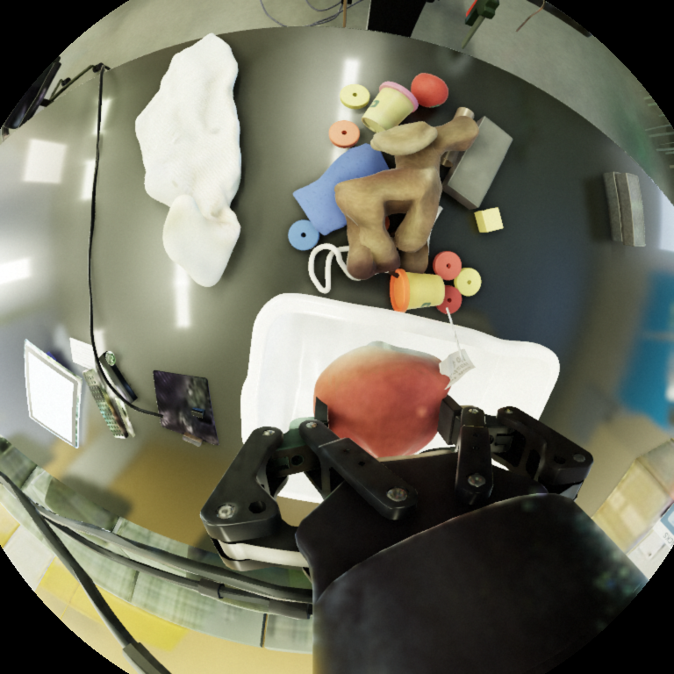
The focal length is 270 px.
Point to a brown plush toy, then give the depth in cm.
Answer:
[416,155], 22.9 cm

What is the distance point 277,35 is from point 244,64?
2.74 inches

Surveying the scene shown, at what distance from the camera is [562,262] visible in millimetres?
313

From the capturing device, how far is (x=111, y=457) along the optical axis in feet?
1.53

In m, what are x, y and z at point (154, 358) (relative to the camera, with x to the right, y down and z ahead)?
(-0.295, 0.035, 0.371)

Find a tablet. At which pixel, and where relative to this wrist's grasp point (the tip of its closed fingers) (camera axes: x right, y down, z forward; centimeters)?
(46, 376), offset (-66.7, 4.5, 18.0)

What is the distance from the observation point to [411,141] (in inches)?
8.42

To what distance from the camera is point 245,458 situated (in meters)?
0.09

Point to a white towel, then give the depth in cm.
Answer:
(196, 180), 24.7 cm

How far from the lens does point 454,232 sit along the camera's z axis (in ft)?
1.01

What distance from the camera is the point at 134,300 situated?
0.34 metres

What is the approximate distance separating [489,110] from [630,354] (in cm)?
60.0

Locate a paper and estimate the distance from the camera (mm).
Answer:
(82, 357), 373 mm

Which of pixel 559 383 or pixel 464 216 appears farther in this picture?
pixel 559 383

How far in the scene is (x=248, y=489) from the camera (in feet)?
0.24

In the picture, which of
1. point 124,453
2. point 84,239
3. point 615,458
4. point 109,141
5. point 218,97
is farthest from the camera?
point 615,458

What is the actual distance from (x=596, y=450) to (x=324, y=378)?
83.3 centimetres

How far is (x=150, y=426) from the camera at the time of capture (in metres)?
0.42

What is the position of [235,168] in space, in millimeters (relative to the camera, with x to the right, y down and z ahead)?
(-116, -194, 257)

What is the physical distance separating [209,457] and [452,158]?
0.60 meters
